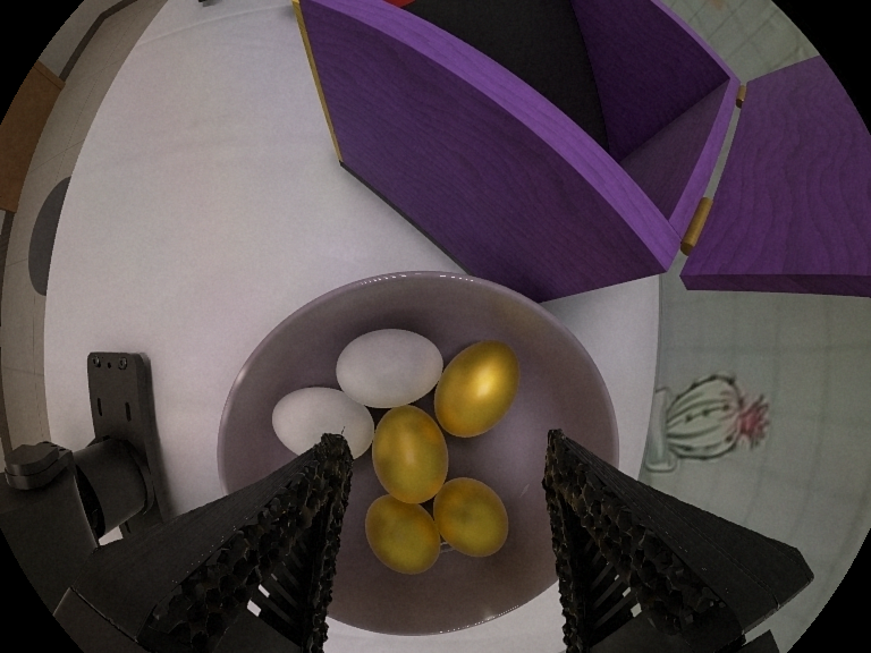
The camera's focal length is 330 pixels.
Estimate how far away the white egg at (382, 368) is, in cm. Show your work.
Physical size: about 5.6 cm
Endpoints: (337, 368), (442, 368)
Apparent size = 442 - 337 = 105 px
Distance from the camera = focal length * physical size / apparent size = 330 * 5.6 / 105 = 17.6 cm
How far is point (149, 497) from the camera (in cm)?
16.0
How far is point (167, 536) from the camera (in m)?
0.032
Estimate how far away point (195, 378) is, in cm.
19.5
